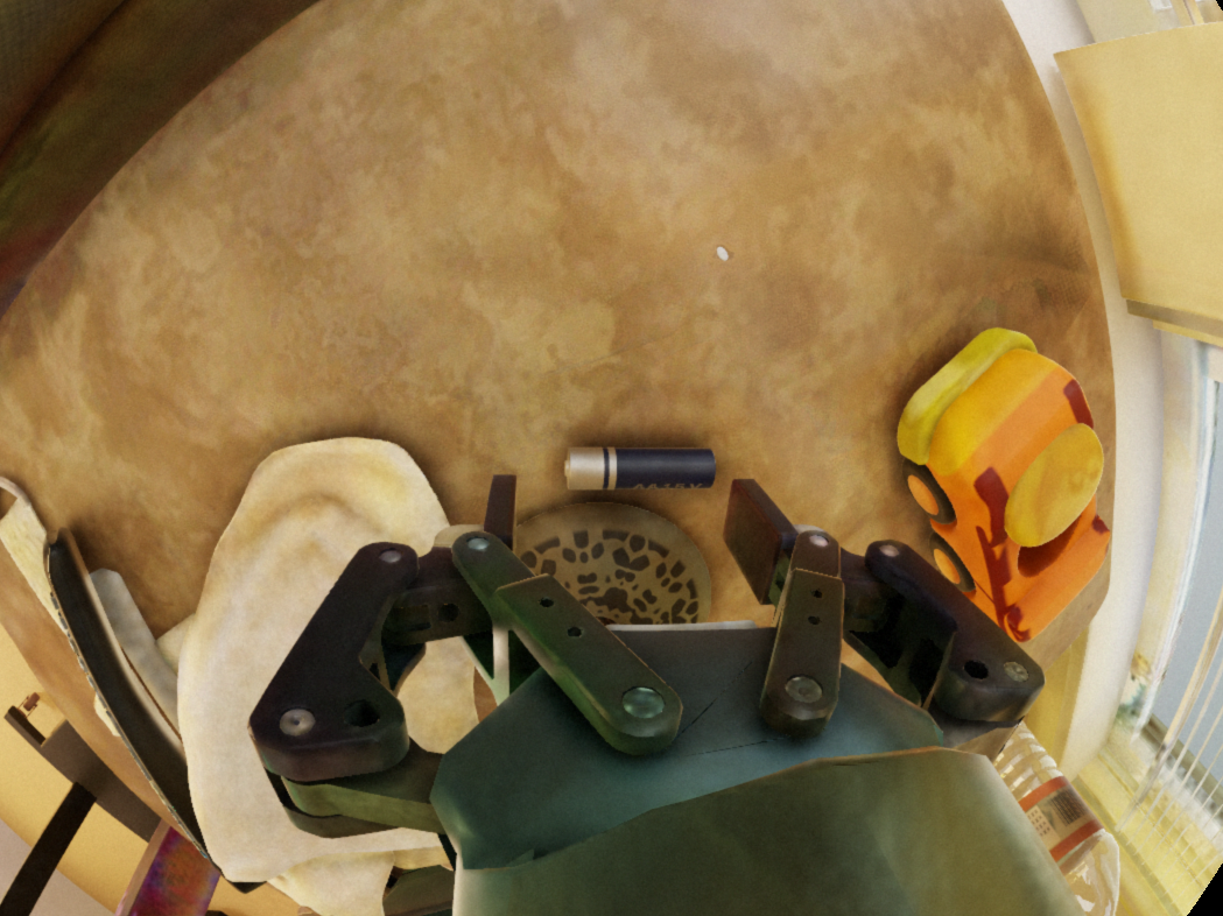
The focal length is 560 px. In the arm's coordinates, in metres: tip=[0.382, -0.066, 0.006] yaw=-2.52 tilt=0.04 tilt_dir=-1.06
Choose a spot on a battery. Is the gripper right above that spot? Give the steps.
Battery: pixel (616, 466)
Where the gripper would land: (617, 485)
Offset right in the image ≈ -0.001 m
Offset up in the image ≈ 0.006 m
Image right, in the arm's axes = (cos(yaw), sin(yaw)) = (cos(-2.52), sin(-2.52)) = (-0.813, -0.582)
Image up, in the arm's axes = (-sin(yaw), cos(yaw)) = (0.582, -0.813)
Move = offset right × image right + offset up × image up = -0.001 × (-0.813, -0.582) + 0.006 × (0.582, -0.813) = (0.004, -0.004) m
Goal = tip + move = (0.382, -0.066) + (0.004, -0.004) = (0.386, -0.070) m
Distance to move = √(0.004² + (-0.004)²) = 0.006 m
Lined up (within 0.02 m)? 0.006 < 0.02, so yes
